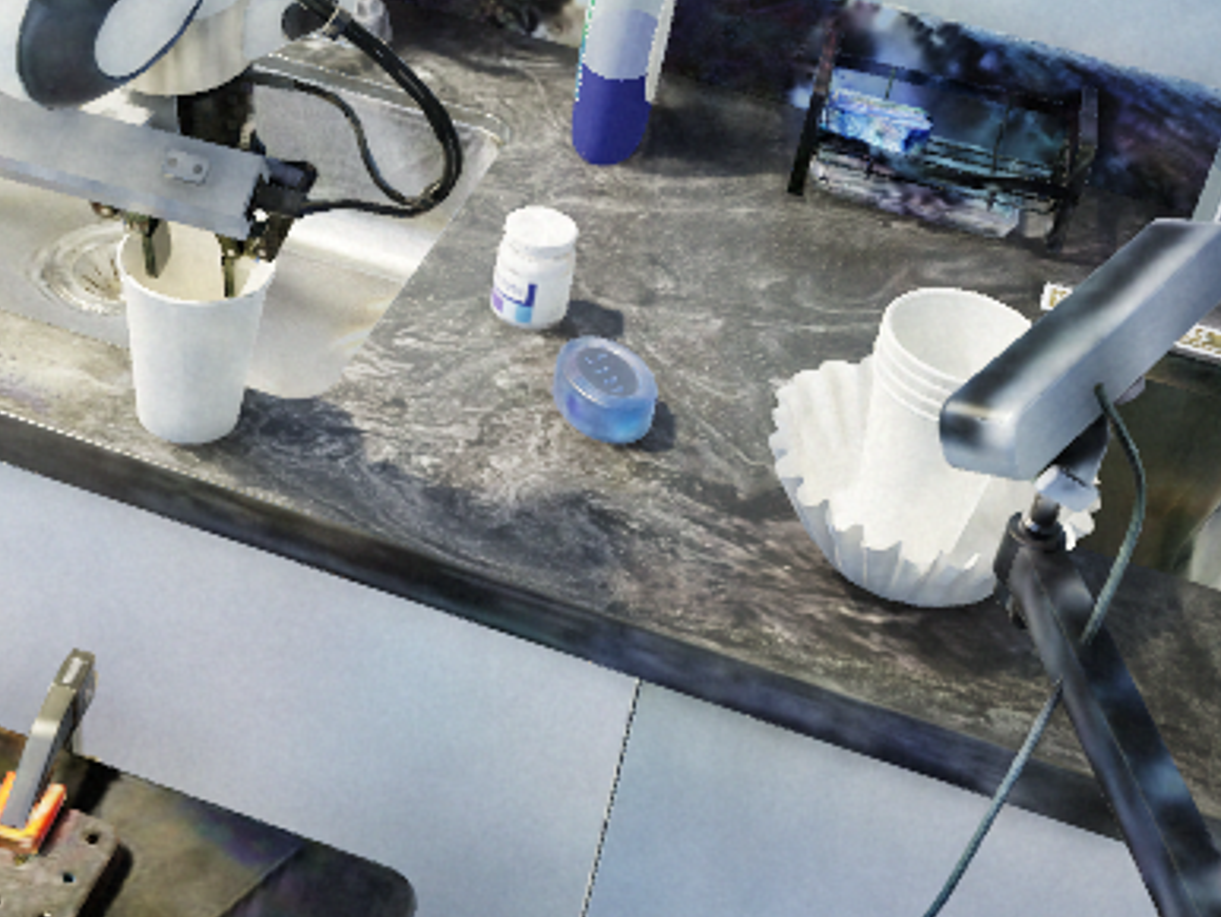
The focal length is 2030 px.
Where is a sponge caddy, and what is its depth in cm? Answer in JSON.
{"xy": [1054, 235], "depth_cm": 141.0}
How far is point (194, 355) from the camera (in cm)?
110.4
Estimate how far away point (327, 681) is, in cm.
118.5
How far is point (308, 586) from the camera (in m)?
1.151
